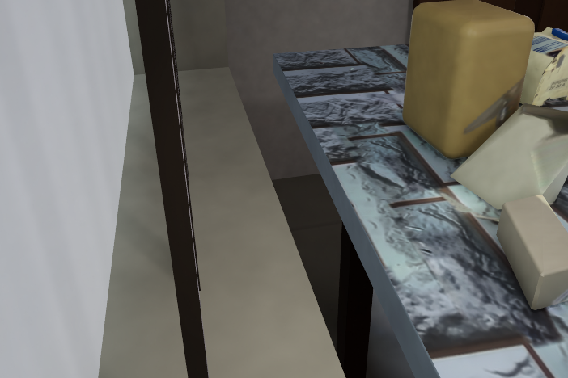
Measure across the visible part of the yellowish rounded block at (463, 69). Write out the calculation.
True size: about 14.7 cm
Opposite edges: (445, 157), (478, 0)
Size in pixels = sqrt((478 - 445)^2 + (157 - 0)^2) = 160 px
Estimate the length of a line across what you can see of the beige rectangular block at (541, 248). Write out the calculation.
True size: about 7.2 cm
Opposite edges: (518, 199), (566, 301)
Size in pixels = sqrt((566 - 518)^2 + (301 - 199)^2) = 113 px
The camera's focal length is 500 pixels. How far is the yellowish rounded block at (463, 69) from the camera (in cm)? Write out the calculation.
Depth = focal length * true size / size in pixels = 500 * 14.7 / 160 = 45.9 cm
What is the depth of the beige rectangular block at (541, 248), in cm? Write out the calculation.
Depth = focal length * true size / size in pixels = 500 * 7.2 / 113 = 31.9 cm
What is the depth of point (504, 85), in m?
0.43
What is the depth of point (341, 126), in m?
0.53
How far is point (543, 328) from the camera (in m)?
0.29
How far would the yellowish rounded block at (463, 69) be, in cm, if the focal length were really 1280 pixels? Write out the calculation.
Depth = focal length * true size / size in pixels = 1280 * 14.7 / 160 = 117.6 cm
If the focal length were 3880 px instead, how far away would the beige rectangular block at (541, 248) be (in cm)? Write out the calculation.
Depth = focal length * true size / size in pixels = 3880 * 7.2 / 113 = 247.2 cm
